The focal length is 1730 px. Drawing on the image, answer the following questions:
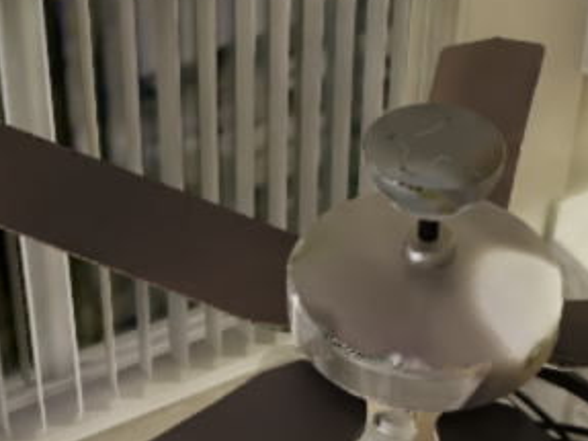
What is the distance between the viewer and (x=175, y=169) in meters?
3.313

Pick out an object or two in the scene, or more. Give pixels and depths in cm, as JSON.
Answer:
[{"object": "ceiling fan blades", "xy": [296, 419], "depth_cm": 179.7}]

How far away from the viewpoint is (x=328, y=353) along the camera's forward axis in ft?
5.814

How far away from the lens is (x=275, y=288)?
196.0 centimetres

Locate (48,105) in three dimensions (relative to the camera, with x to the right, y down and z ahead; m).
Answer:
(-0.443, -0.207, 3.149)

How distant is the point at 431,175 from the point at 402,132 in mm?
73

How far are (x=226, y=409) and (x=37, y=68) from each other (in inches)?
56.12

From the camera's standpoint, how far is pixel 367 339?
174.5 cm

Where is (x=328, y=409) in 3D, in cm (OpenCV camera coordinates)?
(3.7, 19.8, 180.9)

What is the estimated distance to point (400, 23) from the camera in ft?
11.180

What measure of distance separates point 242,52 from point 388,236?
58.00 inches

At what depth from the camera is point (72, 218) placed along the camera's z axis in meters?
2.069

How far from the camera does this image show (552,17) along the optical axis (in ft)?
11.655

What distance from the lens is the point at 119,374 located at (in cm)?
363.7
